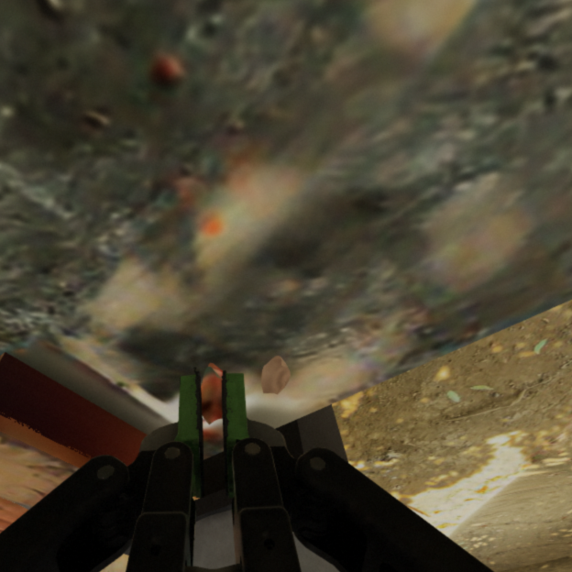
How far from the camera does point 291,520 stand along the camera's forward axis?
108mm

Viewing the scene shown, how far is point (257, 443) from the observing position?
11.2 centimetres

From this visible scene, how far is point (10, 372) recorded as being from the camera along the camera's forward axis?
153 mm

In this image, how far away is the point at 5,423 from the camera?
0.14 m

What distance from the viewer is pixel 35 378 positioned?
163 mm

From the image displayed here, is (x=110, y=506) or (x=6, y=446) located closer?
(x=110, y=506)

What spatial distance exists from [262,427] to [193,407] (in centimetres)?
2.5

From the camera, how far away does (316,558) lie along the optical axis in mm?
251

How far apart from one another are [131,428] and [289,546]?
153 millimetres

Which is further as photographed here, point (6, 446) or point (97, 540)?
point (6, 446)

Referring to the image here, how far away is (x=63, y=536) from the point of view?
0.08 metres

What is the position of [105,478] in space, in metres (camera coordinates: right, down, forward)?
(-0.050, 0.054, 0.094)

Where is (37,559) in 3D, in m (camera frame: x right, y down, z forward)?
(-0.057, 0.063, 0.075)

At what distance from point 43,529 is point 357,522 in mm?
76

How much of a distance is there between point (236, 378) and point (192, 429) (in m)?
0.03

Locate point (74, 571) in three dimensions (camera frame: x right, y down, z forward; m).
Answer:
(-0.058, 0.079, 0.092)

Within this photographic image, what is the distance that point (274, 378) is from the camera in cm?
19.1

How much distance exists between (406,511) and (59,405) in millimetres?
157

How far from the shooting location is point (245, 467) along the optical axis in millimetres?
103

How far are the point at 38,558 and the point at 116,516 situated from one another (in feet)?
0.07
